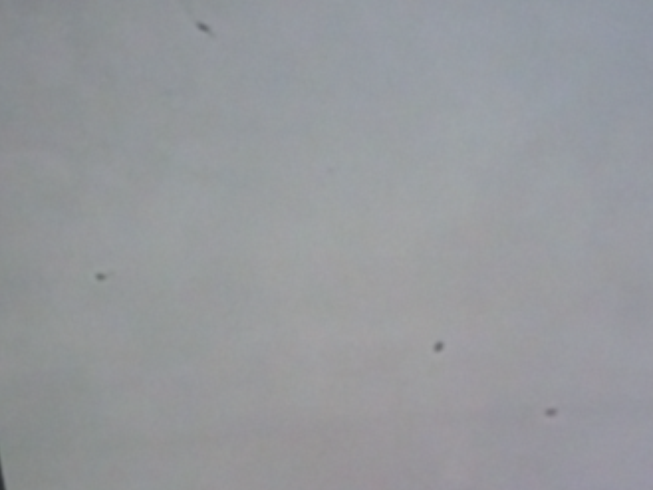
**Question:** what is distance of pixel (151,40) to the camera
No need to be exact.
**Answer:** It's 13 in away.

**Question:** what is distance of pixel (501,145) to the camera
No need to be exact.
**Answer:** It's 12 in away.

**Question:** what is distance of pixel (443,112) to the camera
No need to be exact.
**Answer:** It's 12 in away.

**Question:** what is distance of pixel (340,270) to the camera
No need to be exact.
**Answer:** It's 12 in away.

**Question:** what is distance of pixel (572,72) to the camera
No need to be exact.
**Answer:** It's 12 in away.

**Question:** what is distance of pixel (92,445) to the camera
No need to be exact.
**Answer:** It's 12 in away.

